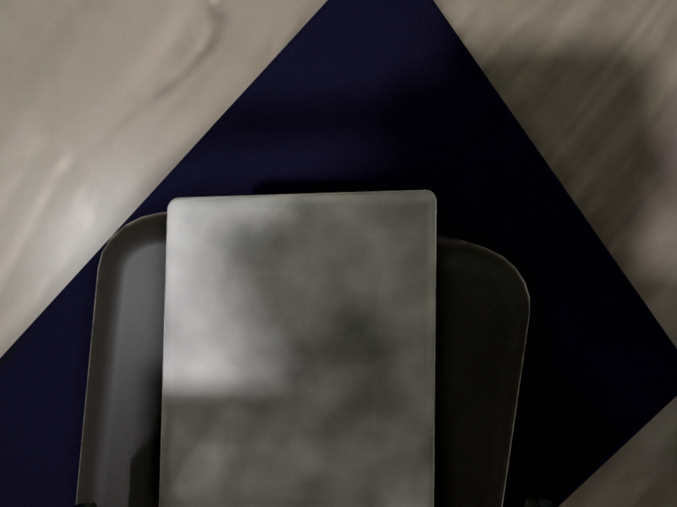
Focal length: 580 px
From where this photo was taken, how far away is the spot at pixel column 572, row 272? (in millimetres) ~137 millimetres
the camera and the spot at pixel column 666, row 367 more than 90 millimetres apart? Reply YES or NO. YES
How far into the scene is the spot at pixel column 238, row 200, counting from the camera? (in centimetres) ~9.4 centimetres
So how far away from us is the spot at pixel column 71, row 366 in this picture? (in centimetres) ~13.3 centimetres
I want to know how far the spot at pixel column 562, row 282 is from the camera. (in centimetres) ~13.7 centimetres
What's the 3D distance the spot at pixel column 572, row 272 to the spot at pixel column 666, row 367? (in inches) ~1.3 inches
